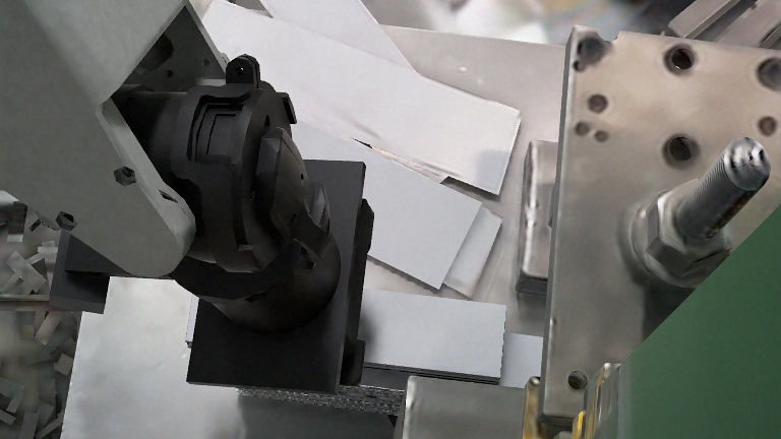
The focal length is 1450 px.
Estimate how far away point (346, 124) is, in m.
0.84
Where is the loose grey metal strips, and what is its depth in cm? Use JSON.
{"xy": [410, 119], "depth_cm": 84.1}
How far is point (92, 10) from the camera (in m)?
0.45
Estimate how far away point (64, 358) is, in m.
1.55
